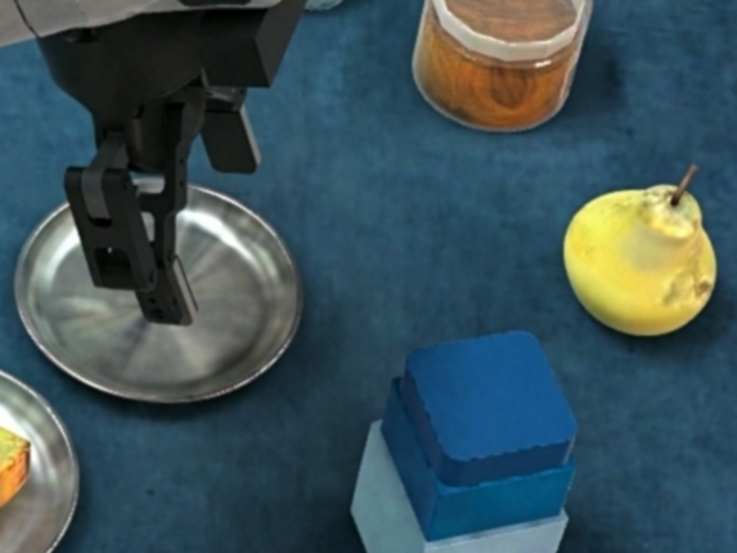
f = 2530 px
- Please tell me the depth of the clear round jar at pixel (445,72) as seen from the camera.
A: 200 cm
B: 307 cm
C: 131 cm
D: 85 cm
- C
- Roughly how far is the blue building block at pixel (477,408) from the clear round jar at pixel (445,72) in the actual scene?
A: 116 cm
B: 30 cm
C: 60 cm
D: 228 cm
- B
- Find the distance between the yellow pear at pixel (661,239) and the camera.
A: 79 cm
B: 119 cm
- B
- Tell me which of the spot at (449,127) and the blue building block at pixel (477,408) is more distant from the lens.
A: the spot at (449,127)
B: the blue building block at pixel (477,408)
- A
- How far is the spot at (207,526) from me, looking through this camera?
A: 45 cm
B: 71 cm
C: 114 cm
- C
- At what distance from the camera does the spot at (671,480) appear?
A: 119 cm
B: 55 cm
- A
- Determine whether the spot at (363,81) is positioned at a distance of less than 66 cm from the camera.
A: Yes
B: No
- B
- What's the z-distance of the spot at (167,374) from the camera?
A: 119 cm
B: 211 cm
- A
